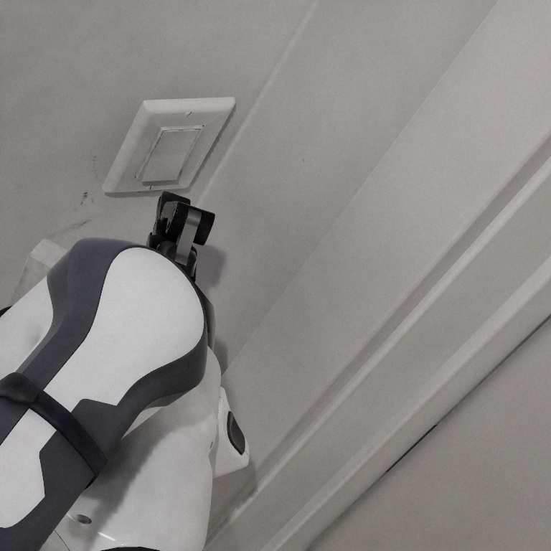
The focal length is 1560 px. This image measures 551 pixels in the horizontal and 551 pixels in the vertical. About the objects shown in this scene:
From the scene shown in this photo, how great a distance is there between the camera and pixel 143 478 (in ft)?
2.873

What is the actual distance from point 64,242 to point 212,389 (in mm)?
306

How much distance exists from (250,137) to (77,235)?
0.580ft

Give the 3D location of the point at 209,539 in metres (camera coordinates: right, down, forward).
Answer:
(-0.054, 0.214, 1.264)

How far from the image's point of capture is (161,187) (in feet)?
3.863

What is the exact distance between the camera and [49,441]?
0.734 meters

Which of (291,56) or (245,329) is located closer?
(291,56)

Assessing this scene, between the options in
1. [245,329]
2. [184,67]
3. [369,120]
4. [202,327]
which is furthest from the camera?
[245,329]

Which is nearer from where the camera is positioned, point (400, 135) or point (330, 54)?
point (400, 135)

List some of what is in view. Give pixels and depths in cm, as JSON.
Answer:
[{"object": "rocker light switch", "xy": [168, 155], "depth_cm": 113.3}]

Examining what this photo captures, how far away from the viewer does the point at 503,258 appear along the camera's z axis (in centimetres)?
89.5

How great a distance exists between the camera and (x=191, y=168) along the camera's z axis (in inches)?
45.83

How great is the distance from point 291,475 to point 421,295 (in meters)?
0.275

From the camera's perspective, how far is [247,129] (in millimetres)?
1139

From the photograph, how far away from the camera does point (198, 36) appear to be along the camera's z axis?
1.026m

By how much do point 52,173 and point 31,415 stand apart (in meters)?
0.420

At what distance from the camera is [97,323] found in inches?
31.17

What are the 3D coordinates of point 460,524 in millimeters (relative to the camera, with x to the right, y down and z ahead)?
(132, 178, 1112)
